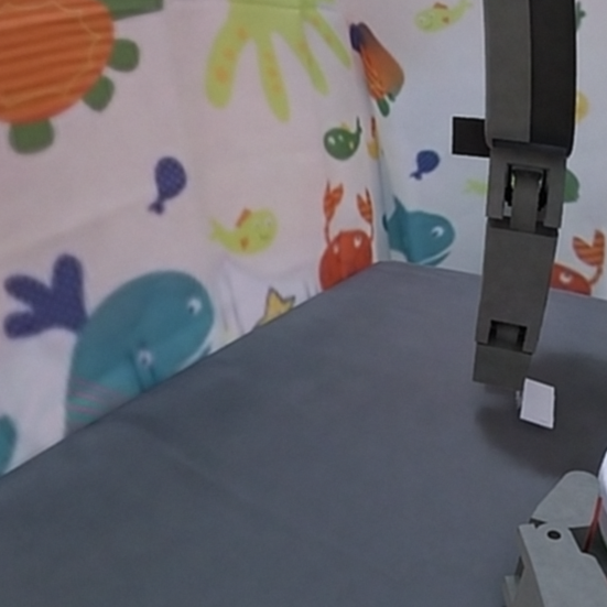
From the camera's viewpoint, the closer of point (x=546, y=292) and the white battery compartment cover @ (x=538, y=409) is point (x=546, y=292).
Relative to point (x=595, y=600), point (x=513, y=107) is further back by 0.068 metres.
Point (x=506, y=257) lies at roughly 0.219 metres from the camera.
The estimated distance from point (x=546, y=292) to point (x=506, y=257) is 0.029 metres.
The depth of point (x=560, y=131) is 0.173 metres.
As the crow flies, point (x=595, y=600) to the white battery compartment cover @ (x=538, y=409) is 0.193 metres.
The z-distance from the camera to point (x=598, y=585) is 0.117 metres.
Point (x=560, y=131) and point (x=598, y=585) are 0.179 metres apart.
